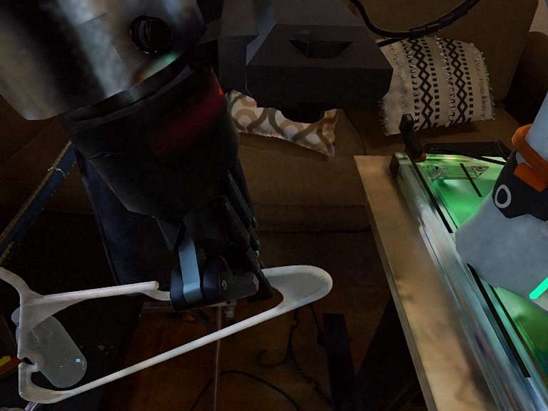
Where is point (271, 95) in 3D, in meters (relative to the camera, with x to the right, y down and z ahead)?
(-0.001, -0.033, 0.106)

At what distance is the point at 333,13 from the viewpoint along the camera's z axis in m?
0.114

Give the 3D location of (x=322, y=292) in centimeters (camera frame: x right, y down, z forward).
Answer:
(3.7, 6.6, 26.8)

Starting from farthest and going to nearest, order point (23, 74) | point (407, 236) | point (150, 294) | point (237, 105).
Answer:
point (237, 105) > point (407, 236) > point (150, 294) > point (23, 74)

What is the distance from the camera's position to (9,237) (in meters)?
0.331

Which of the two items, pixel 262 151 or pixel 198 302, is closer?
pixel 198 302

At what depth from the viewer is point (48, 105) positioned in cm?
12.2

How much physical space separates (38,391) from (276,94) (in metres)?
0.475

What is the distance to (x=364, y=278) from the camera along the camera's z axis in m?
1.330

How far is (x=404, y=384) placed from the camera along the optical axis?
2.095 feet

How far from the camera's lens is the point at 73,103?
0.397 ft

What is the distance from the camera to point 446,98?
1225 mm

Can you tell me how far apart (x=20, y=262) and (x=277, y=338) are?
777 millimetres

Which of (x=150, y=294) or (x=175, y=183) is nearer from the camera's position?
(x=175, y=183)

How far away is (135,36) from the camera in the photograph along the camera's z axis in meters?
0.115

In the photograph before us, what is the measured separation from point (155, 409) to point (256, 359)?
0.323 metres

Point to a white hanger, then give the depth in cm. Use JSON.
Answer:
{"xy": [292, 280], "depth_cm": 26.0}

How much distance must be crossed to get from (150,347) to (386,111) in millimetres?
1122
